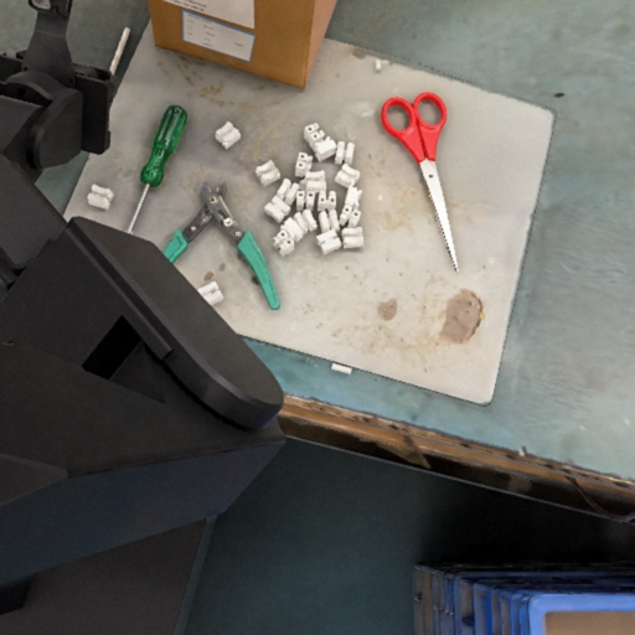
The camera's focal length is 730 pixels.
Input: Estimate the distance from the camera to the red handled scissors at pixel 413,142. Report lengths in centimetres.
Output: I'd say 75.1 cm.
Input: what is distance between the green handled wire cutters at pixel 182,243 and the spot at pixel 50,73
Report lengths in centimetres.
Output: approx 18.7 cm
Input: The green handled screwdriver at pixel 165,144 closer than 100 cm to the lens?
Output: Yes.
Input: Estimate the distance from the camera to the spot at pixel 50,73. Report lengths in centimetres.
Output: It's about 61.8 cm away.
